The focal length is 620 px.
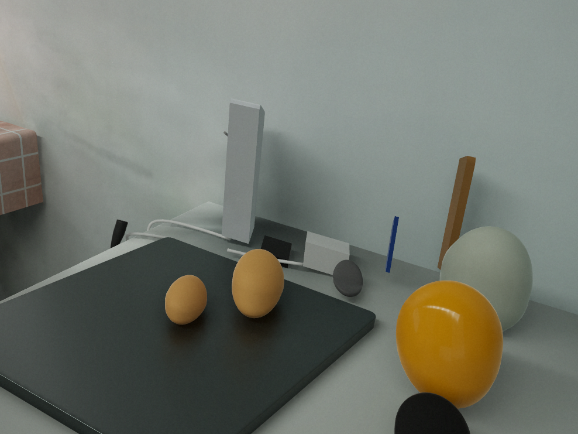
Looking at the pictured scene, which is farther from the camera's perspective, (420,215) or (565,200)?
(420,215)

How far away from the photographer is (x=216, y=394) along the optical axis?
42.3cm

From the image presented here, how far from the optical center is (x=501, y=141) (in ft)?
1.94

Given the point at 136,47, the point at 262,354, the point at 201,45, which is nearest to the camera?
the point at 262,354

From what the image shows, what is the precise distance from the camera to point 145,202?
845 millimetres

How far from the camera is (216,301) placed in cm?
53.4

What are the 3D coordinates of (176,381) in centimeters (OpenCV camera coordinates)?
(-7.8, 11.5, 43.1)

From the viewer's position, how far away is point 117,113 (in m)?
0.82

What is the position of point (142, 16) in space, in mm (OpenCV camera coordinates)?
(-178, -243, 753)

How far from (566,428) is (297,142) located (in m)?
0.40

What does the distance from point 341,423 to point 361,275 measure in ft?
0.63

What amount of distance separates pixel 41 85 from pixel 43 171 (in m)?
0.13

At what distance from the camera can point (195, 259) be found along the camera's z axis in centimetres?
60.1

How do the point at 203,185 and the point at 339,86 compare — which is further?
the point at 203,185

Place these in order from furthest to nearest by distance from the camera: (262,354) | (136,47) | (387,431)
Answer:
1. (136,47)
2. (262,354)
3. (387,431)

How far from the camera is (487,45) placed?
0.57 meters

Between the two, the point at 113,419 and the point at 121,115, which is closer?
the point at 113,419

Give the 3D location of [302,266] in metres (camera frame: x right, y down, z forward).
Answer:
(0.014, 0.050, 0.634)

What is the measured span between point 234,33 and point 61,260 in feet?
1.61

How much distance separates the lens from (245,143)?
622 millimetres

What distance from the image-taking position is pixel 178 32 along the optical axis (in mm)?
734

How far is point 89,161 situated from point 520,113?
58.2 centimetres

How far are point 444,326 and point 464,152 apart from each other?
0.852 feet
